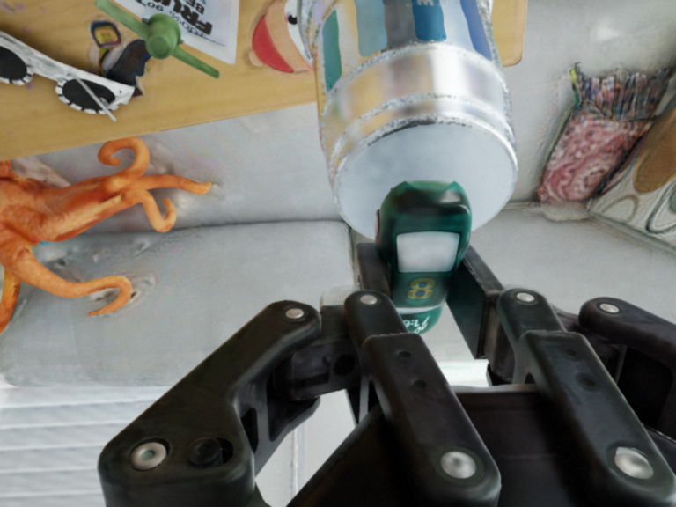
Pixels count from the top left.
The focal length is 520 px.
Input: Could you figure out which of the red patterned cloth @ x=584, y=173 and the pouch @ x=162, y=31 is farther away?
A) the pouch
B) the red patterned cloth
Output: B
Input: Please verify whether the lens is less than 11in from the green toy car @ x=421, y=282.
A) No
B) Yes
Output: B
Input: Is it the spot at x=196, y=46 or the spot at x=405, y=260 that's closer to the camera?
A) the spot at x=196, y=46
B) the spot at x=405, y=260
Output: B
